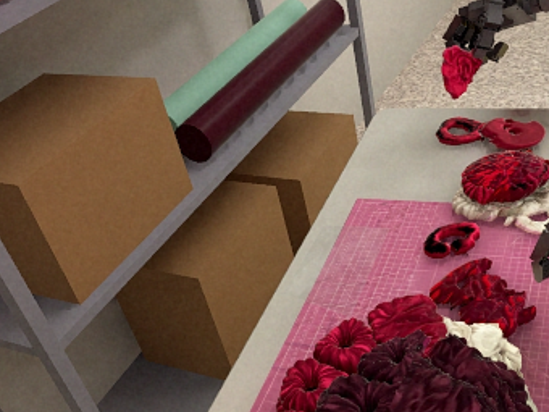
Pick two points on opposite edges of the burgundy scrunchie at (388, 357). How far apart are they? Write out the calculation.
Actual size: about 8.9 cm
Edges: (366, 352), (440, 362)
Size in pixels = sqrt((440 - 366)^2 + (362 - 352)^2) = 75 px
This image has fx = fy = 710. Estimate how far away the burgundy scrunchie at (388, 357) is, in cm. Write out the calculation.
Distance from the camera = focal length * actual size / size in pixels = 710 * 8.9 / 75 = 84.3 cm
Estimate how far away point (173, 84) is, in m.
1.962
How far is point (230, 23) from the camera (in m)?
2.157
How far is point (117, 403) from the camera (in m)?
1.843
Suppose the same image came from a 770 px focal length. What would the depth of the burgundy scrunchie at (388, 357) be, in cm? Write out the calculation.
Distance from the camera = focal length * actual size / size in pixels = 770 * 8.9 / 75 = 91.4 cm
